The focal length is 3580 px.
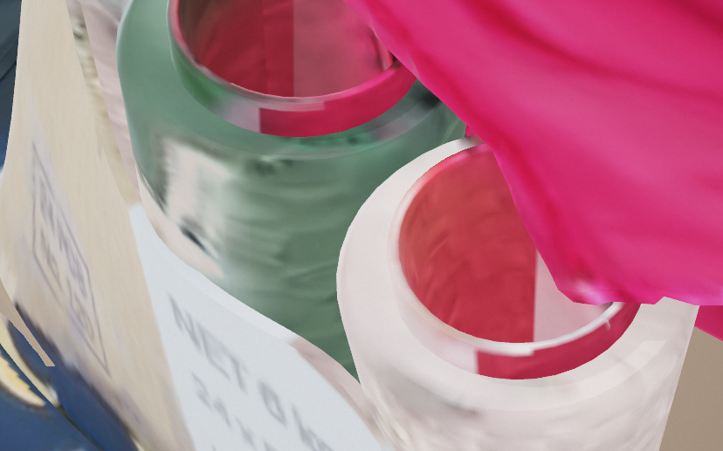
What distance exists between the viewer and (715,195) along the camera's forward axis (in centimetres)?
55.7

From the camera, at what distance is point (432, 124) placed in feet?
1.922

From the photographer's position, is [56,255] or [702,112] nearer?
[702,112]

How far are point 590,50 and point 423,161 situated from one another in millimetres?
32

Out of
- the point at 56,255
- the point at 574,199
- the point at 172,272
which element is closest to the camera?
the point at 574,199

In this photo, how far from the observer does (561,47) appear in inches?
22.68

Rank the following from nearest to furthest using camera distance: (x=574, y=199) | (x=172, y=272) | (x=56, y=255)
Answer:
(x=574, y=199) → (x=172, y=272) → (x=56, y=255)

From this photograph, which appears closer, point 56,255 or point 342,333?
point 342,333

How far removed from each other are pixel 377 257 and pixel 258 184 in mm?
26

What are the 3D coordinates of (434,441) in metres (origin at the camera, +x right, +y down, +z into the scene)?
(0.011, 0.034, 0.563)

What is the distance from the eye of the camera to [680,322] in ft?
1.832

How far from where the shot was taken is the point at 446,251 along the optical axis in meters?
0.582

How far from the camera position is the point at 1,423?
0.719 meters

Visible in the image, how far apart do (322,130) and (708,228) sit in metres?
0.070

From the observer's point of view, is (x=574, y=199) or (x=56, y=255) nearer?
(x=574, y=199)

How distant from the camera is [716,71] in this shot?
573mm

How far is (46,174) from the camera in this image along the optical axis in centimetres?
69.0

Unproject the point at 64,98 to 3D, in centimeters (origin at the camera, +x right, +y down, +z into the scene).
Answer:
(-5.5, -2.4, 66.1)

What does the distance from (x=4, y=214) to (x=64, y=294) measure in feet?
0.112

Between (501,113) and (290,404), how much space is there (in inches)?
2.80

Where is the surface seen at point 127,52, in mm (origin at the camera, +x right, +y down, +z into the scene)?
(-39, -29, 594)

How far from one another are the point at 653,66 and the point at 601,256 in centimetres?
3.9

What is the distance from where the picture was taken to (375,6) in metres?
0.581
